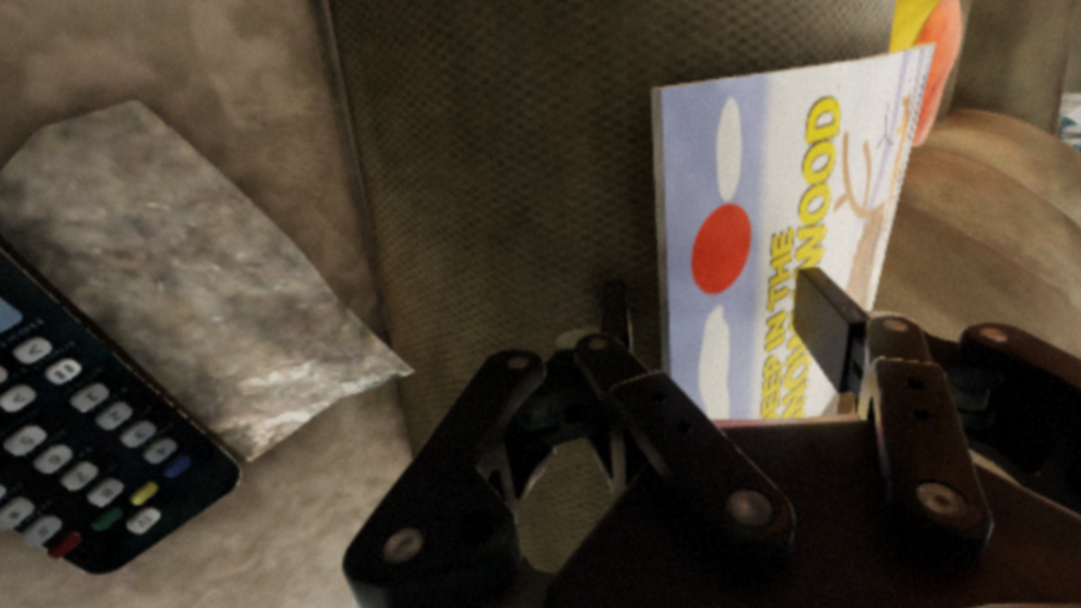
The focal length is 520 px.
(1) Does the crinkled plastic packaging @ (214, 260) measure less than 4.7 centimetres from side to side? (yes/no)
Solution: No.
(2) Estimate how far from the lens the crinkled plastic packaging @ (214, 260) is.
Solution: 15.9 centimetres.
